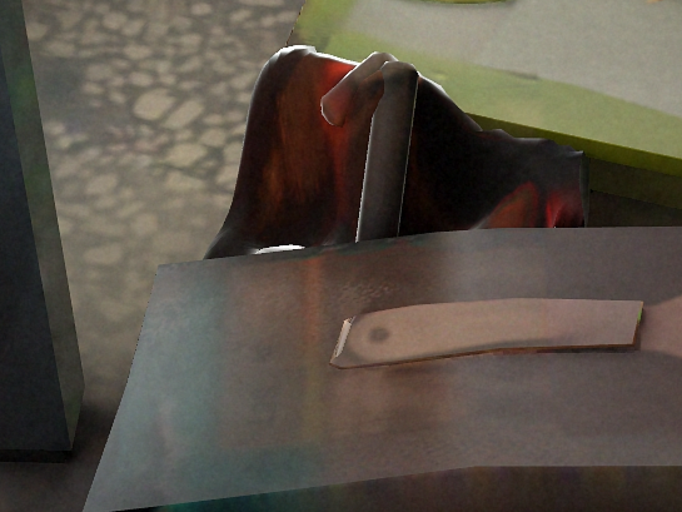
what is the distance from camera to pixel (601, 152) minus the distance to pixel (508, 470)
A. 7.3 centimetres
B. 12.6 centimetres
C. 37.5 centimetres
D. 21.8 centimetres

B.

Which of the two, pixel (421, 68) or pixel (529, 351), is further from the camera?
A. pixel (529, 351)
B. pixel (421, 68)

B.

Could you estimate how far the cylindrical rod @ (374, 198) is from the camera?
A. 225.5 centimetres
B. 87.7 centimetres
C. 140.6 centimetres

B.

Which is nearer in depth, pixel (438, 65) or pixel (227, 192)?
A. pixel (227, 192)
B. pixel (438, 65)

B.

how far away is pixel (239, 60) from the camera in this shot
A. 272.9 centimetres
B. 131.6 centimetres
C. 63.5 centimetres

B.

